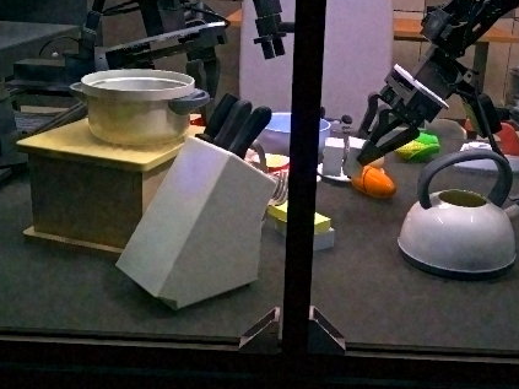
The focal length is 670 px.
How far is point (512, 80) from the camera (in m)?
1.415
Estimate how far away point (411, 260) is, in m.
0.702
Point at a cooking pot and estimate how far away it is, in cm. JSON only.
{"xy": [131, 106], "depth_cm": 66.4}
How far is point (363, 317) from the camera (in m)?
0.604
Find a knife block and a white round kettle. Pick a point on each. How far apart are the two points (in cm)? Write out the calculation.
Knife block: pixel (174, 261), depth ≈ 57.2 cm
White round kettle: pixel (448, 241), depth ≈ 67.6 cm
Difference across the image ≈ 25.2 cm
Depth difference = 67.6 - 57.2 = 10.4 cm
Straight-line distance = √(difference across the image² + depth difference²) = √(25.2² + 10.4²) = 27.3 cm
